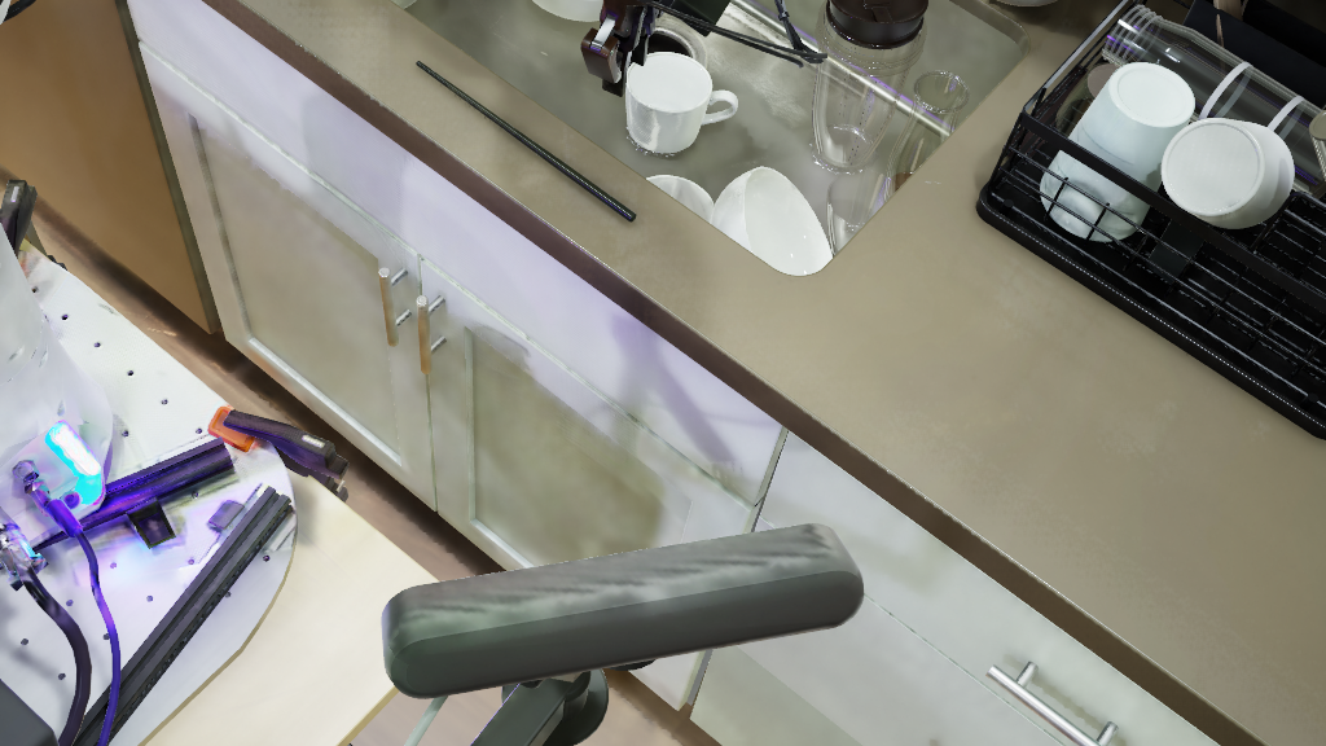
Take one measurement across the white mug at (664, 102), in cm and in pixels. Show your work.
Physical span ≈ 10.8 cm
Edges: (626, 135), (706, 69)
Apparent span = √((706 − 626)² + (135 − 69)²) = 104 px
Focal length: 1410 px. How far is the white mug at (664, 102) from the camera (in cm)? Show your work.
Distance = focal length × physical span ÷ apparent span = 1410 × 10.8 ÷ 104 = 146.4 cm
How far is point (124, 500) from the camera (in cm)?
106.7
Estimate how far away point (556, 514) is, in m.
1.632
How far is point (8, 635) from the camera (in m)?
1.026
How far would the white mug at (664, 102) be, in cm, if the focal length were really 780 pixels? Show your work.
Distance = focal length × physical span ÷ apparent span = 780 × 10.8 ÷ 104 = 81.0 cm
